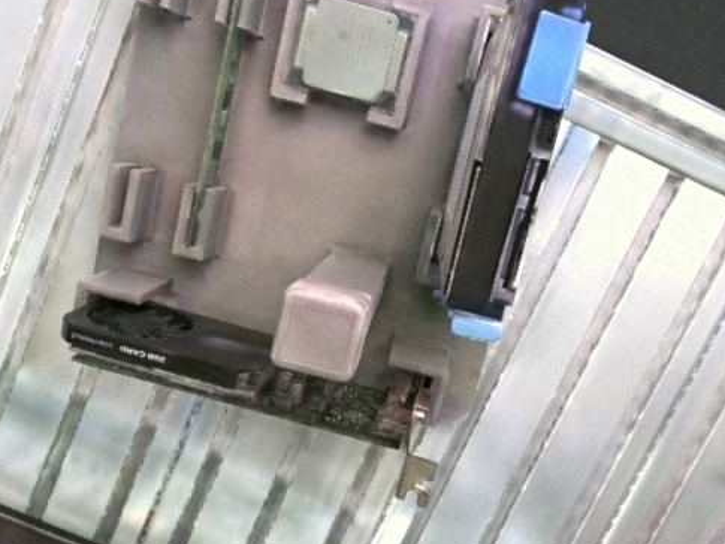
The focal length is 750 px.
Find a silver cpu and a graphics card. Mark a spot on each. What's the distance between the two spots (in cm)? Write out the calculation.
Silver cpu: at (363, 36), depth ~ 35.3 cm
Graphics card: at (262, 386), depth ~ 33.4 cm
Gap in the image plane ~ 16.8 cm
Depth gap = 35.3 - 33.4 = 1.9 cm
Straight-line distance = sqrt(gap in the image plane**2 + depth gap**2) = sqrt(16.8**2 + 1.9**2) = 16.9 cm
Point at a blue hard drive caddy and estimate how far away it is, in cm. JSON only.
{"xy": [537, 100], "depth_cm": 22.3}
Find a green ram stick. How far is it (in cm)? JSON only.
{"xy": [230, 65], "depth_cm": 35.2}
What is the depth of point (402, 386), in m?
0.355
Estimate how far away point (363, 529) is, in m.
0.425
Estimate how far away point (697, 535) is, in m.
0.427
